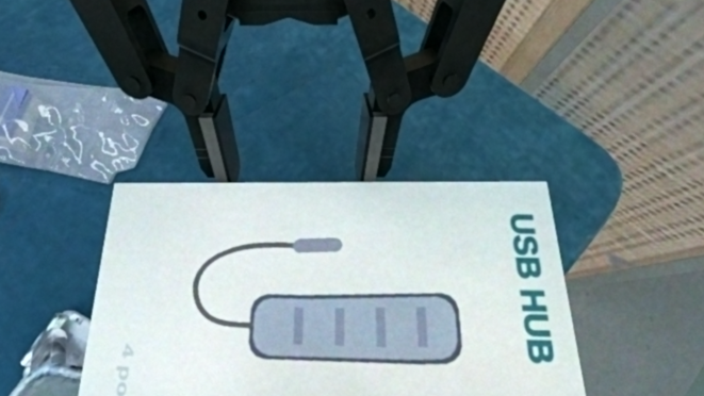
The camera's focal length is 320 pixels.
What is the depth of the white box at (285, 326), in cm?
12.9
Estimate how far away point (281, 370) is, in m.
0.126
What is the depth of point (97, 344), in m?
0.129
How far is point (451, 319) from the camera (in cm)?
13.1
